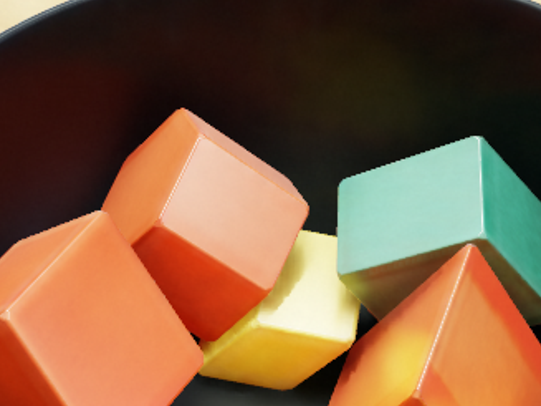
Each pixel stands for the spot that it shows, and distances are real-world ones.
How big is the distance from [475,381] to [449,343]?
0.01 meters

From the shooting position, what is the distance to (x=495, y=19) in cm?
60.3

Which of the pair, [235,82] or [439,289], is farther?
[235,82]

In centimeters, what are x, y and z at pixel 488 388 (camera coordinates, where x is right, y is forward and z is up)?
(4.1, 57.0, -3.5)

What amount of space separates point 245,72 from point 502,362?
8.6cm

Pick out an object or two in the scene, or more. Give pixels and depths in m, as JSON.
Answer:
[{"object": "red cube", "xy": [65, 342], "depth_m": 0.558}, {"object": "teal block", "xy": [381, 204], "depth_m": 0.591}]

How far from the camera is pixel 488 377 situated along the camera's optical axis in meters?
0.57

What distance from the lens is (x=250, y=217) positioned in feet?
1.93

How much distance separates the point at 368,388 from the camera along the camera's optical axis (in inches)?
22.76

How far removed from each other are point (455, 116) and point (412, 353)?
0.231ft

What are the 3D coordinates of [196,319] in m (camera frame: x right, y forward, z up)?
(-0.015, 0.596, -0.023)

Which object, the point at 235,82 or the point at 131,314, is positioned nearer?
the point at 131,314

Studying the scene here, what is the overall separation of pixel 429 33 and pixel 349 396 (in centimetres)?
7.8

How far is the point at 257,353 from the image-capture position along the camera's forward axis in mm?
596

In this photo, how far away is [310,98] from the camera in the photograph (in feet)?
2.04

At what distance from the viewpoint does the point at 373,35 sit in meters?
0.61

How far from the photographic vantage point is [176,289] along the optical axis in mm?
591
